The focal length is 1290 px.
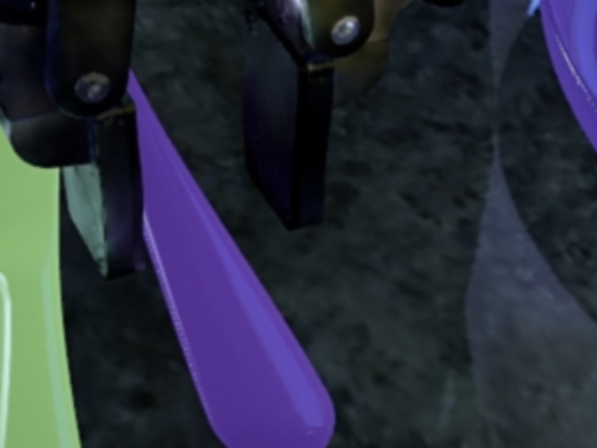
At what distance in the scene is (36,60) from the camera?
0.197m

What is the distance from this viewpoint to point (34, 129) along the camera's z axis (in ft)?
0.671

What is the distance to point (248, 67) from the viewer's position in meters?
0.237

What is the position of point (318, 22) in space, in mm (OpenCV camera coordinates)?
(3, -32, 208)

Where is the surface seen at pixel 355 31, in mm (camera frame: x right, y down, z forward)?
(9, -31, 213)

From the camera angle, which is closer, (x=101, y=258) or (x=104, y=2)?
(x=104, y=2)

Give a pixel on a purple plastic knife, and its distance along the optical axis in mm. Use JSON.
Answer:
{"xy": [242, 370], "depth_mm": 225}

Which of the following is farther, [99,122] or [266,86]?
[266,86]

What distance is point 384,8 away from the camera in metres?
0.220

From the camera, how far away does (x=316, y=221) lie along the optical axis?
0.241 metres

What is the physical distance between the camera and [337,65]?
0.223m

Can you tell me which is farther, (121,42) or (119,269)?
(119,269)

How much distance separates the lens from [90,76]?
0.195 metres

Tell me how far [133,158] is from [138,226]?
0.015m

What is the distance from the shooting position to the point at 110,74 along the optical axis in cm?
19.7

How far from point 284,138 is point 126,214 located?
0.031 m
